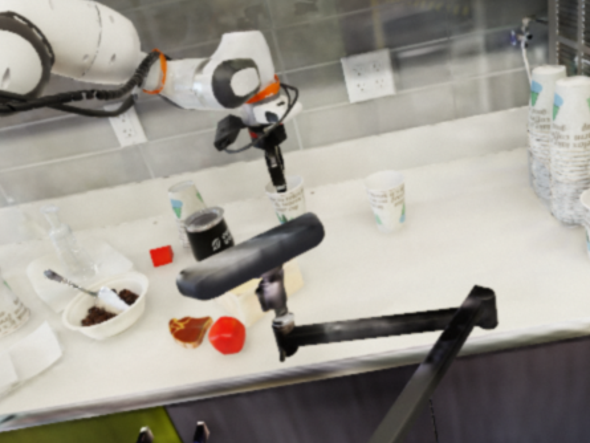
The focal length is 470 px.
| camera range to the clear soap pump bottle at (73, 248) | 110.7 cm |
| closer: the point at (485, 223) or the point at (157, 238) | The point at (485, 223) |
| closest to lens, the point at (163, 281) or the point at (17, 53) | The point at (17, 53) |
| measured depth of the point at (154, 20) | 108.4 cm |
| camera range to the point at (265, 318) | 87.4 cm |
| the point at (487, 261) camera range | 84.4 cm |
